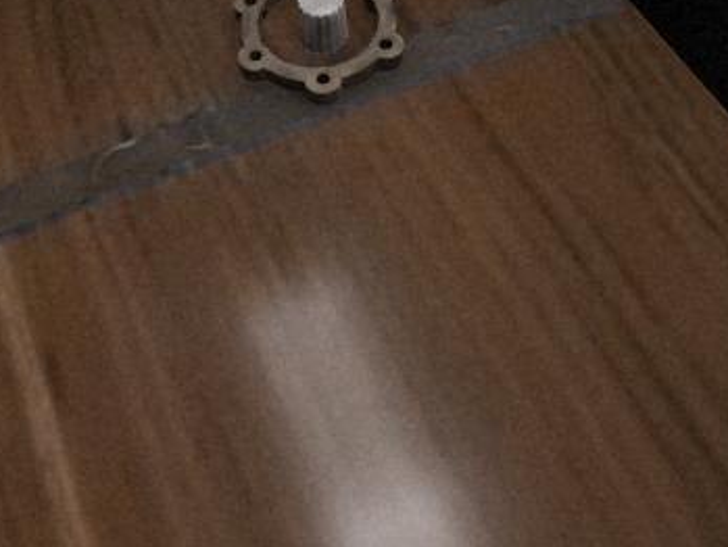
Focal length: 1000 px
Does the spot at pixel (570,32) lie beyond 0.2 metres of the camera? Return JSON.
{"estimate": true}

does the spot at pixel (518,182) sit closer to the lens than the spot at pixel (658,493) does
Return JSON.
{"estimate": false}

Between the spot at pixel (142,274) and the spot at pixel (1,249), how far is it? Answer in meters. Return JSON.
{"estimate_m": 0.05}

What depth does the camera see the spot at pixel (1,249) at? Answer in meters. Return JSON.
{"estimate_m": 0.29}

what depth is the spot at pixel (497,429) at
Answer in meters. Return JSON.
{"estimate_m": 0.27}

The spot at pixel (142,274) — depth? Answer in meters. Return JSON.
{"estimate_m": 0.29}

